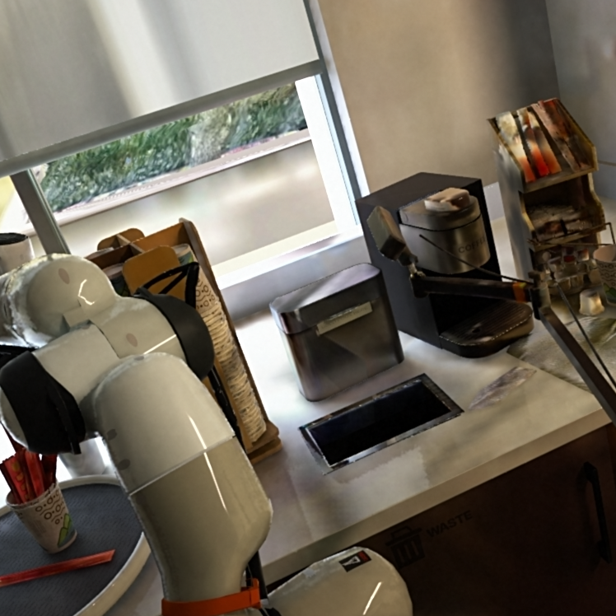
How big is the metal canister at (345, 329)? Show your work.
True size ≈ 24.2 cm
Endpoints: (285, 351), (392, 313)
Size in pixels = √((392 − 285)² + (351 − 313)²) = 114 px
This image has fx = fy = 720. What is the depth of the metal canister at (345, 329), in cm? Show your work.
Distance from the camera = focal length × true size ÷ size in pixels = 720 × 24.2 ÷ 114 = 152.8 cm
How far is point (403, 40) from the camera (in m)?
2.016
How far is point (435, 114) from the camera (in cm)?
211.2
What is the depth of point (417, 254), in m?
1.507
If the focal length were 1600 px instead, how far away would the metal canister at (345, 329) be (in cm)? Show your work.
Distance from the camera = focal length × true size ÷ size in pixels = 1600 × 24.2 ÷ 114 = 339.6 cm
